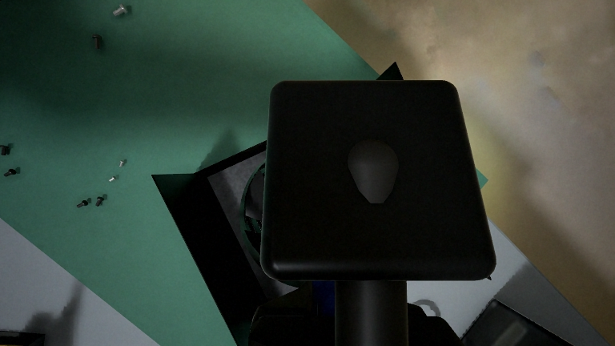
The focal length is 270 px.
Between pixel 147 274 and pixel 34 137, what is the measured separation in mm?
138

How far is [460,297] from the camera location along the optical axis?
0.809 feet

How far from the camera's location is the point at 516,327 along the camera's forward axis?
216mm

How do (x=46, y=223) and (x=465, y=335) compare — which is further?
(x=465, y=335)

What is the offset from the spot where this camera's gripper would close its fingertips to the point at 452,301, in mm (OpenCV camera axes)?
(122, 43, 73)

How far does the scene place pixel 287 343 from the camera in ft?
0.282

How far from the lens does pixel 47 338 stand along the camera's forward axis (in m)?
0.211

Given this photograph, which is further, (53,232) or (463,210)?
(53,232)

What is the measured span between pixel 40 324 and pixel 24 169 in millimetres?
123

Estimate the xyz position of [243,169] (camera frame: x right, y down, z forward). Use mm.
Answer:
(-48, -3, 197)

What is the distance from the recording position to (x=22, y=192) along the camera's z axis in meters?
0.206

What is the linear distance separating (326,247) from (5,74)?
11.71 inches

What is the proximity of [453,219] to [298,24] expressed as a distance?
22.8 centimetres

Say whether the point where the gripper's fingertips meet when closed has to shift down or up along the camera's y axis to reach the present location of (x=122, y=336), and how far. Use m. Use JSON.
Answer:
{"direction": "down", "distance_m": 0.057}

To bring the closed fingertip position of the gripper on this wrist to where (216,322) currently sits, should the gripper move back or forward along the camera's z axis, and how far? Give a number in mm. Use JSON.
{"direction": "forward", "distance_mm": 49}

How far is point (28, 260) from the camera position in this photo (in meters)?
0.209

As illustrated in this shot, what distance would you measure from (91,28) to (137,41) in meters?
0.035

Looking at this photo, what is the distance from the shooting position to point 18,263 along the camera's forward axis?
0.208 m

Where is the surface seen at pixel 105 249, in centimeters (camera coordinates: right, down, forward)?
(-16.2, 6.1, 21.3)

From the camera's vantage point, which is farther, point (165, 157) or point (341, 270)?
point (165, 157)

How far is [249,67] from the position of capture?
223 millimetres

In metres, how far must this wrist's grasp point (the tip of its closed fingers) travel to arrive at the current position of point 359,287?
0.138

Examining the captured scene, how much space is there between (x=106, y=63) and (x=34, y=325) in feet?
0.704

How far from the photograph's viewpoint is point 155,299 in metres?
0.217

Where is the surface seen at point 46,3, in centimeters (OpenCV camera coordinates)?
(-20.3, -13.2, 20.7)
